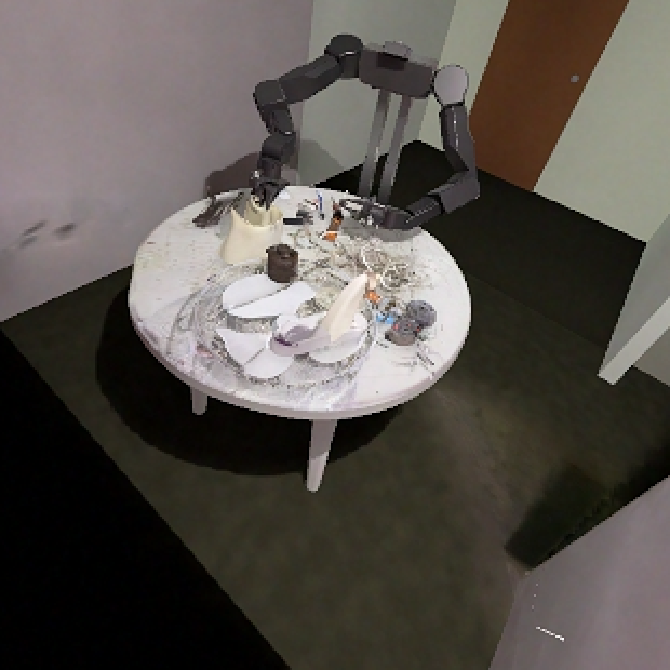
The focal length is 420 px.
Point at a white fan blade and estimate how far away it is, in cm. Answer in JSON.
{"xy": [292, 295], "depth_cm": 126.4}
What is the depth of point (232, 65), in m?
2.257
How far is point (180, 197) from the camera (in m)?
2.433
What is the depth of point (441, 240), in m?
3.133
